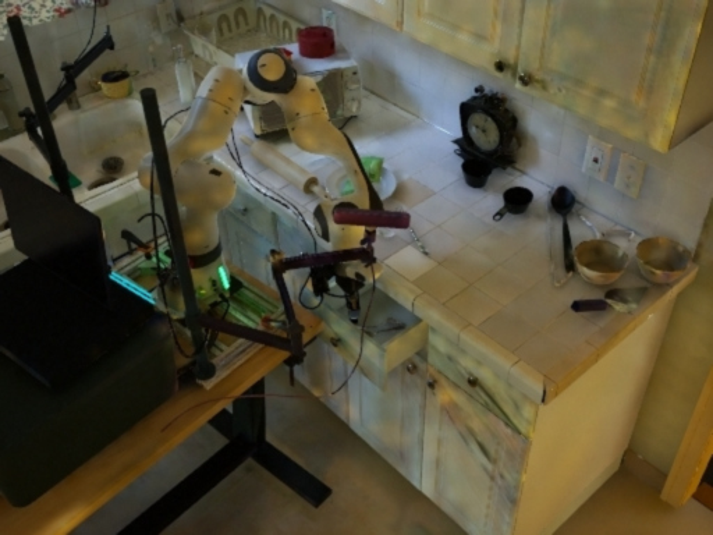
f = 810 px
From the rolling pin near (309, 181) to the point at (616, 41) it is 1.01 m.
The bottle near (181, 77) and the pie server near (612, 298) sit about 1.59 m from each other.
The camera is separated from the point at (359, 351) by 2.08 m.
The estimated depth of the point at (137, 276) from the camera is 2.28 m.
